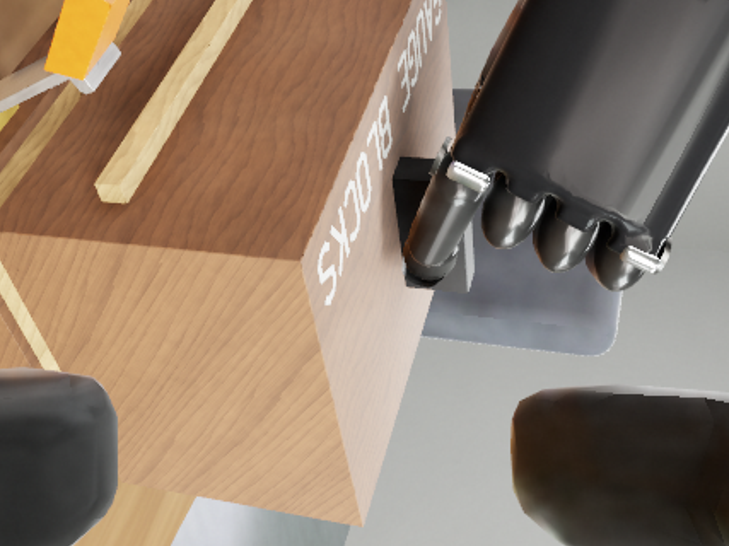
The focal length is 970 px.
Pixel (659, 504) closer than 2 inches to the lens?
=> no
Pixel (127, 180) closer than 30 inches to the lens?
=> yes
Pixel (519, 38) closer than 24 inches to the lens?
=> yes
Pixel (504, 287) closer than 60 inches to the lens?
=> yes
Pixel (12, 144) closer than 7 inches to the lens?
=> no
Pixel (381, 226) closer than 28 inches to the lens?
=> yes
